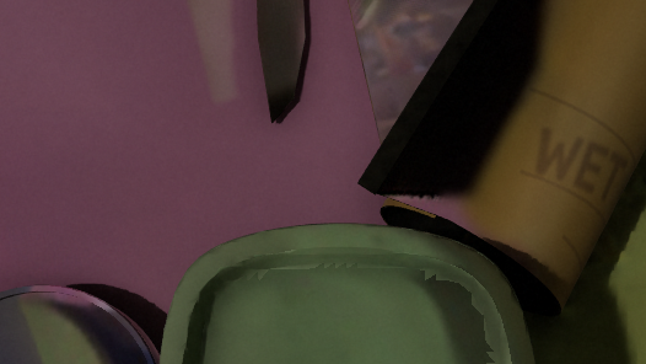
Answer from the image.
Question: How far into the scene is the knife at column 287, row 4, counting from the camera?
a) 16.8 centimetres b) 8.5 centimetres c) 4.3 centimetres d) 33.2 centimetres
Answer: d) 33.2 centimetres

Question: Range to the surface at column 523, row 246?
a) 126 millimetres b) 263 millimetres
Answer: b) 263 millimetres

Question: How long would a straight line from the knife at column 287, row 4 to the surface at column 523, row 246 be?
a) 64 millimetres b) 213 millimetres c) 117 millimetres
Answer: c) 117 millimetres

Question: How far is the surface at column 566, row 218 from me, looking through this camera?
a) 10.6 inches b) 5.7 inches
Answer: a) 10.6 inches

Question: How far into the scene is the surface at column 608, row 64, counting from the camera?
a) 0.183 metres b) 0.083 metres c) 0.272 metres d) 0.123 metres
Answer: c) 0.272 metres

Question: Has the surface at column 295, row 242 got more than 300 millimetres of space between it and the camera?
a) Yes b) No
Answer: b) No

